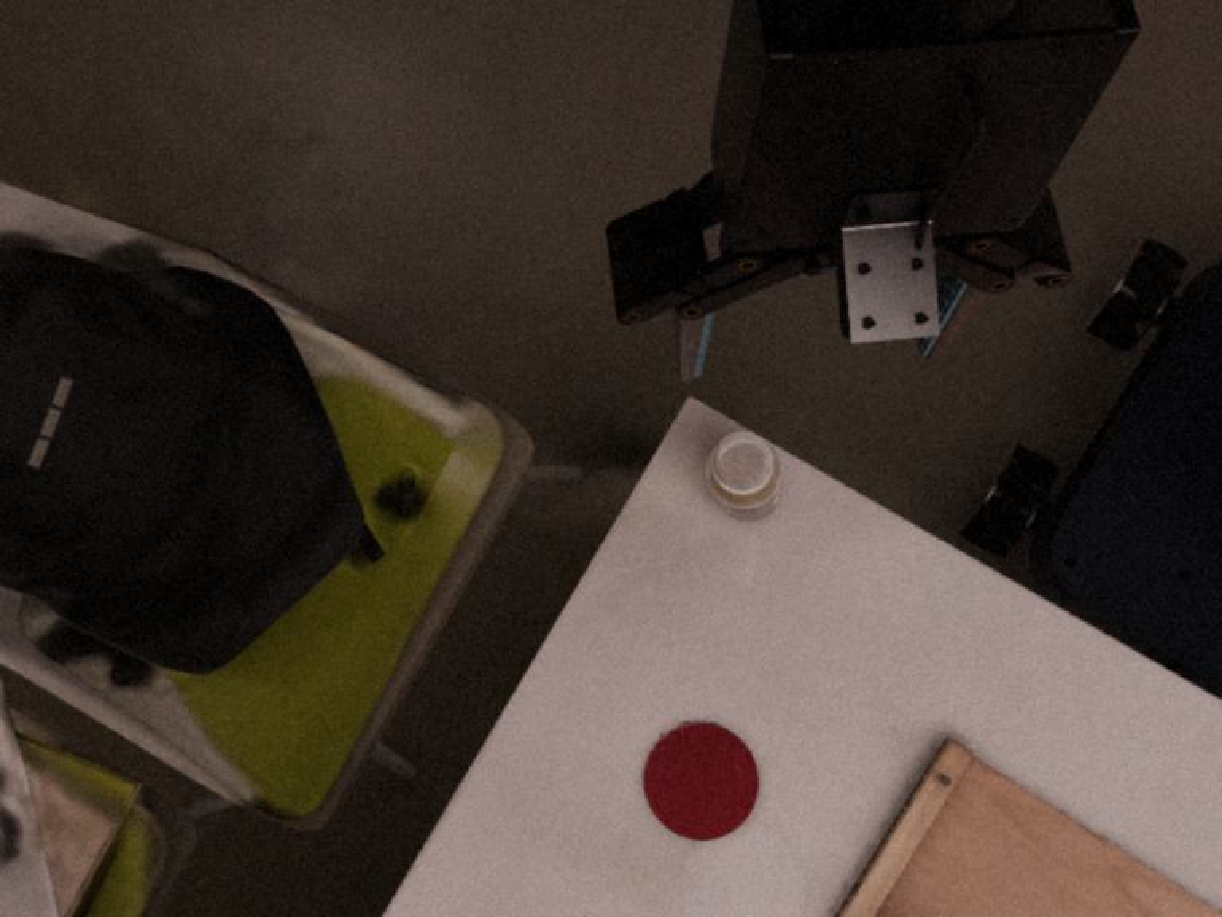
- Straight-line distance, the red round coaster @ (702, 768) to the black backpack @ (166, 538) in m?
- Approximately 0.571 m.
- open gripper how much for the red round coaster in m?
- Just about 0.090 m.
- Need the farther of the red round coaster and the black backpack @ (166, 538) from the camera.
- The black backpack is deeper.
